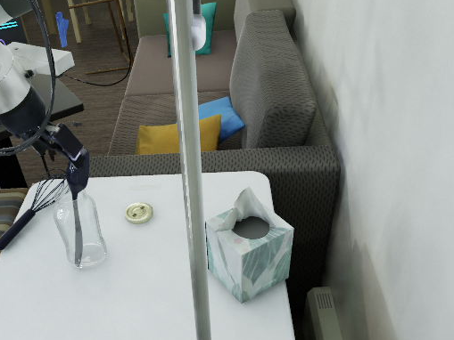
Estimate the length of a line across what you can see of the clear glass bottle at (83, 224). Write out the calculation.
Real size: about 7.9 cm
Edge pixels: (59, 231), (98, 220)
Size in the image = sqrt((98 - 59)^2 + (231 - 220)^2) = 41 px
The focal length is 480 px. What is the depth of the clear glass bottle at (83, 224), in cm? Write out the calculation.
Distance = focal length * real size / size in the image = 480 * 7.9 / 41 = 92.5 cm
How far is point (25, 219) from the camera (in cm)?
108.8
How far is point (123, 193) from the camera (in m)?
1.164
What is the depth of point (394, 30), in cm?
88.7
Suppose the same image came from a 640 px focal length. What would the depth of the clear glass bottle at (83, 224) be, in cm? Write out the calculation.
Distance = focal length * real size / size in the image = 640 * 7.9 / 41 = 123.3 cm
